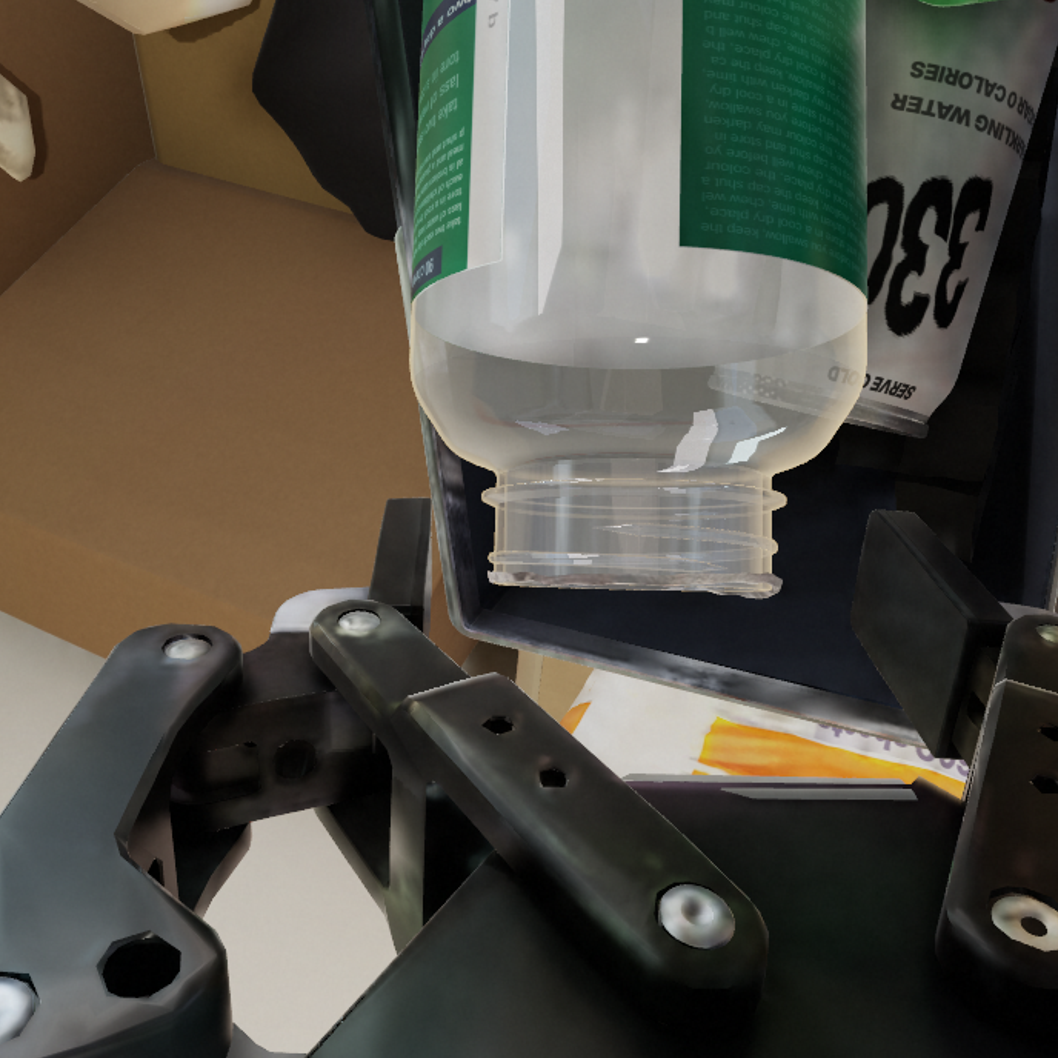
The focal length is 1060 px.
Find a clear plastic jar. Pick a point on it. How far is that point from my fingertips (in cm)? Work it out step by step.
Where the fingertips would meet: pixel (640, 544), depth ≈ 17.9 cm
Clear plastic jar: pixel (715, 349), depth ≈ 15.4 cm
Forward = object depth - fingertip depth = 15.4 - 17.9 = -2.5 cm
Right of the fingertips ≈ 0.8 cm
Down from the fingertips ≈ -3.0 cm
Total distance = √(forward² + right² + down²) = √((-2.5)² + 0.8² + (-3.0)²) = 4.0 cm
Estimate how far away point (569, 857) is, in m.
0.084
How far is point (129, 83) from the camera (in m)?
1.103
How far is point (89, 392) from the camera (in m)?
0.947
